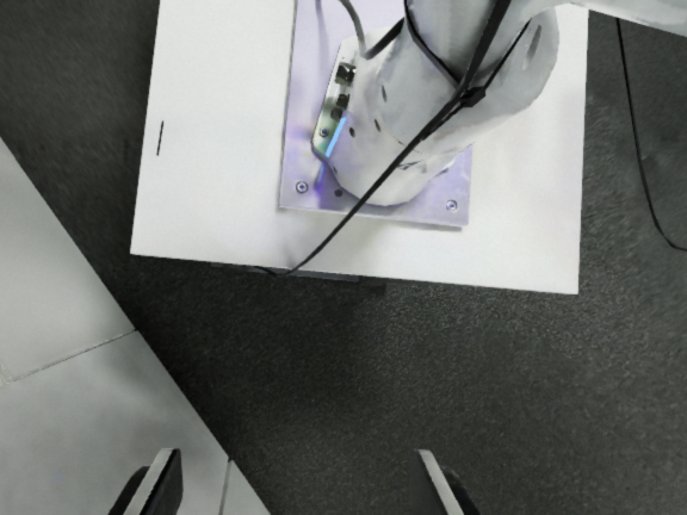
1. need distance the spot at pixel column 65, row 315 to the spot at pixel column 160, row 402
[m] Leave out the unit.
0.302
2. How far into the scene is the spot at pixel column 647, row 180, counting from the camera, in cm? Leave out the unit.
153.8
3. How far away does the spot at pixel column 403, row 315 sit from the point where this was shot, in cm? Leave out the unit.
127.5
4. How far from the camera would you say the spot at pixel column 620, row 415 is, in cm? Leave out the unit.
144.4
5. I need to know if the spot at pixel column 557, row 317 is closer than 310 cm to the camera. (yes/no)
Yes
